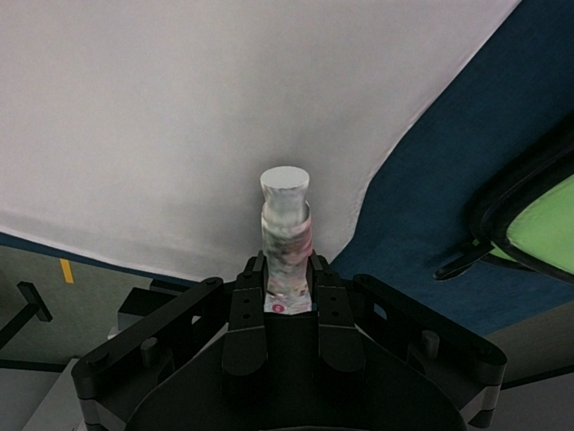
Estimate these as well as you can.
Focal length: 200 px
<question>camera to the spot at 456,193 longer than camera to the spot at 126,66? (Y/N)</question>
<answer>Y</answer>
<question>camera to the spot at 495,53 longer than camera to the spot at 492,310? (Y/N)</question>
<answer>N</answer>
<question>Work out how far the spot at 270,21 is from the camera's viewpoint. I need it in inches. A rough figure will do.</question>
<answer>It's roughly 4 inches from the lens.</answer>
<question>How far off is the spot at 324,32 from whoever took this picture? I need it in inches. A rough figure will do.</question>
<answer>The camera is 4 inches from the spot at 324,32.</answer>
<question>How far is the spot at 456,193 located from the spot at 270,21? I need it in inches. A rough figure will do.</question>
<answer>They're about 6 inches apart.</answer>
<question>Distance between the spot at 495,53 and the spot at 126,66 please
I need it in inches. A rough figure will do.</question>
<answer>Around 7 inches.</answer>
<question>Depth estimate for the spot at 233,85, please. I need it in inches. A rough figure will do.</question>
<answer>Estimated at 4 inches.</answer>
